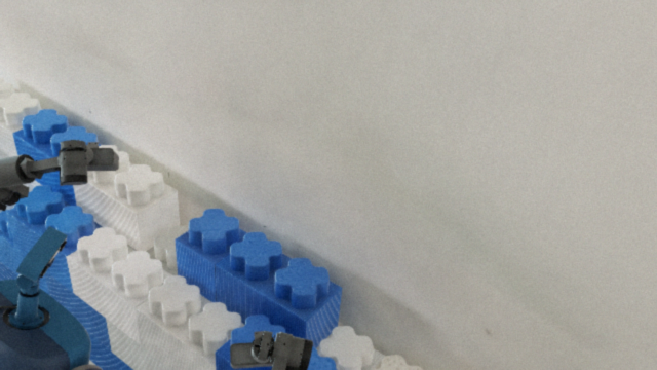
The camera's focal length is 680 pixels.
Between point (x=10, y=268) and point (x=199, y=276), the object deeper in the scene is point (x=10, y=268).
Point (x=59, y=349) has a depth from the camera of 1.36 m.
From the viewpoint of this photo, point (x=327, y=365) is 1.59 m away.
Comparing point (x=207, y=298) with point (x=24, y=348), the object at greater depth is point (x=207, y=298).
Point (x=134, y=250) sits 2.02 m from the camera.
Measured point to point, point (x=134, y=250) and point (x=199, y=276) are 0.28 m apart.
